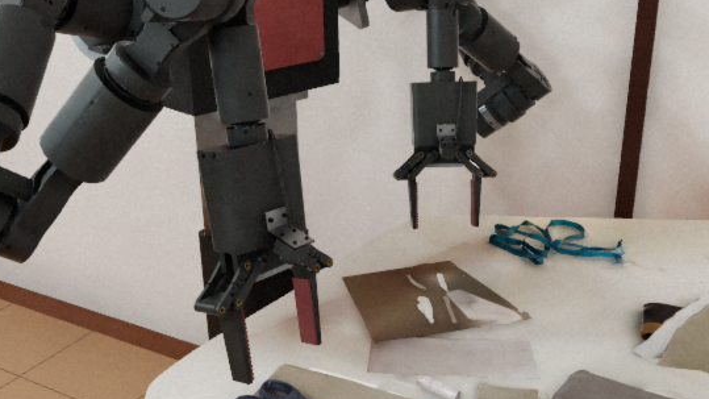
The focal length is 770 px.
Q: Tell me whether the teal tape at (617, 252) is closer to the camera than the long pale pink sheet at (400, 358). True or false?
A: False
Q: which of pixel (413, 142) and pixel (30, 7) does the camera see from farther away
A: Of the pair pixel (413, 142) and pixel (30, 7), the one farther out is pixel (413, 142).
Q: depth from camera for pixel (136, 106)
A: From the viewpoint of this photo, pixel (136, 106) is 26.5 in away.
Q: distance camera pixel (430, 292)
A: The distance between the lens and pixel (430, 292) is 46.3 in.
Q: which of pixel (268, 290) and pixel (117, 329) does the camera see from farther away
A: Of pixel (268, 290) and pixel (117, 329), the more remote from the camera is pixel (117, 329).
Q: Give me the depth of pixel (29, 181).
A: The distance from the camera to pixel (29, 181) is 29.1 in.
